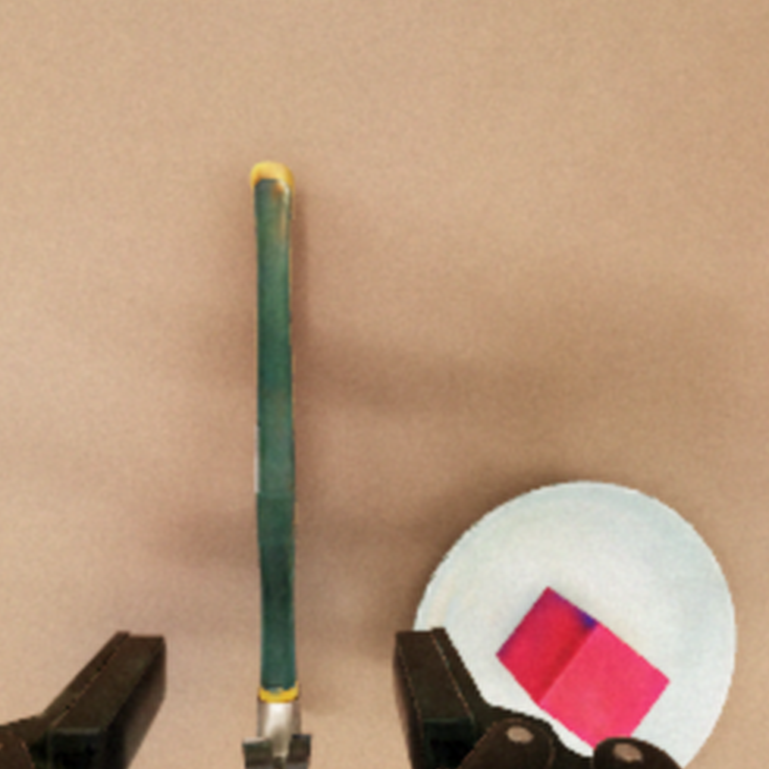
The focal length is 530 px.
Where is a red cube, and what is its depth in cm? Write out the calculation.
Pixel: (575, 670)
Edge pixels: (546, 715), (611, 631)
Span in pixels = √((611 - 546)² + (715 - 631)²) = 106 px
Physical span ≈ 4.9 cm
Depth = focal length × physical span / span in pixels = 530 × 4.9 / 106 = 24.5 cm
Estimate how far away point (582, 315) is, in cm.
29.3
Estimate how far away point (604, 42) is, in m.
0.287
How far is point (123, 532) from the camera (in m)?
0.267
